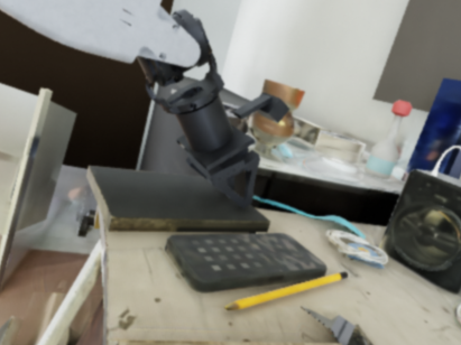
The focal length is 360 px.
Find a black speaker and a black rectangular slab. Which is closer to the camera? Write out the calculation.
Black speaker: at (440, 221), depth: about 46.4 cm
Black rectangular slab: at (162, 205), depth: about 42.1 cm
Comparison: 42.1 < 46.4
Closer to the camera: black rectangular slab
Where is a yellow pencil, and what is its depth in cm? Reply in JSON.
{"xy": [272, 294], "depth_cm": 32.4}
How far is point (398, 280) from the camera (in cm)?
44.4
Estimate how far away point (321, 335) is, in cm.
29.9
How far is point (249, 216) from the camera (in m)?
0.46
